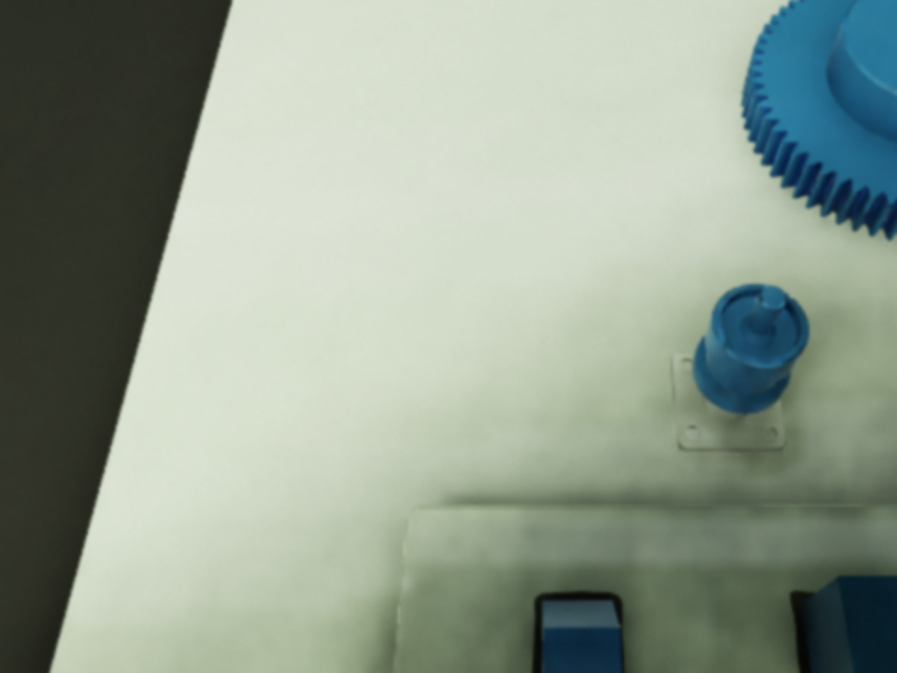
**Question:** The small blue peg: how wide? Tell me briefly.
**Answer:** That'd be about 0.5 inches.

**Question:** The small blue peg — depth? Tell me briefly.
**Answer:** It's roughly 4.5 inches from the lens.

